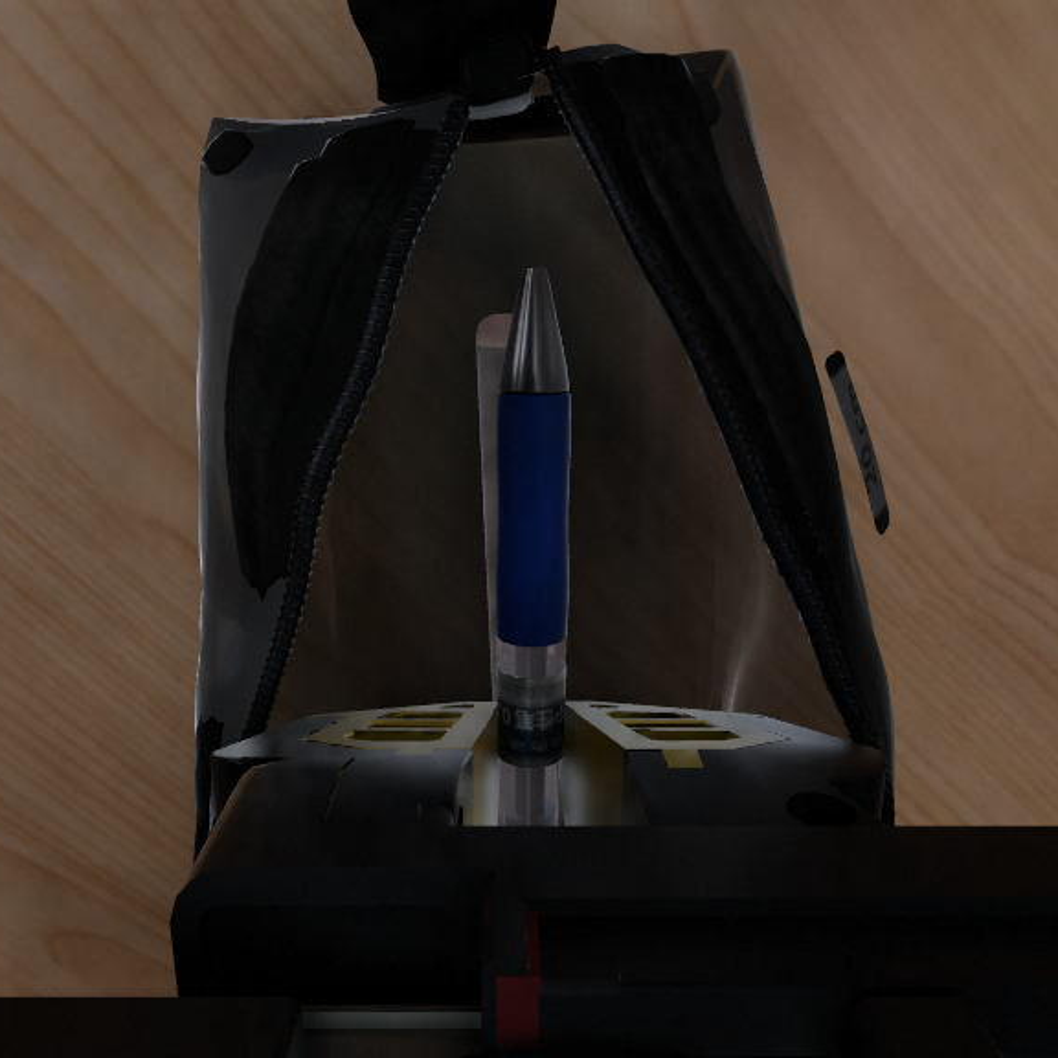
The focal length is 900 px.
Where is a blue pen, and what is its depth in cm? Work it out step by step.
Pixel: (524, 432)
Edge pixels: (495, 546), (567, 546)
Span in pixels = 567 - 495 = 72 px
Physical span ≈ 1.1 cm
Distance = focal length * physical span / span in pixels = 900 * 1.1 / 72 = 13.8 cm
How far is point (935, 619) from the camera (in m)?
0.186
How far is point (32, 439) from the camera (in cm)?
17.3
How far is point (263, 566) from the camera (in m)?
0.105
